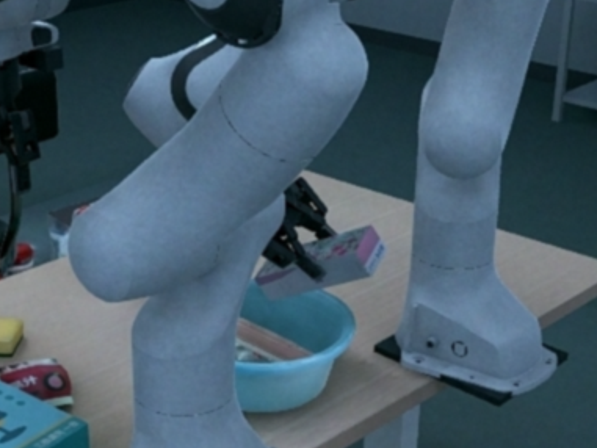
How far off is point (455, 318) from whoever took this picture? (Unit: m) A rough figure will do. The distance between the lens and point (455, 318) is 1.6 m.
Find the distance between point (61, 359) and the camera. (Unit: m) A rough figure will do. The camera is separated from point (61, 359) by 1.6 m.
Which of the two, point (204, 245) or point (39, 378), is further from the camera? Of point (204, 245) and point (39, 378), the one with the larger depth is point (39, 378).
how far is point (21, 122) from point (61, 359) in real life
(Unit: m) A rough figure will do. The vector from point (61, 359) to point (21, 122) has a length of 0.4 m.
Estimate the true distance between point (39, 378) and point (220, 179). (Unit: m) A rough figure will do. The estimated distance from point (220, 179) to point (39, 378) is 0.6 m.
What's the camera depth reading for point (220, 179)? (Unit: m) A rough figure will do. The camera sees point (220, 179) at a depth of 1.0 m.
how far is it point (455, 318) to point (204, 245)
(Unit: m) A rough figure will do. The vector from point (455, 318) to point (204, 245) has a length of 0.6 m.
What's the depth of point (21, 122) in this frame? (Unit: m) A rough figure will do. Point (21, 122) is at a depth of 1.3 m.
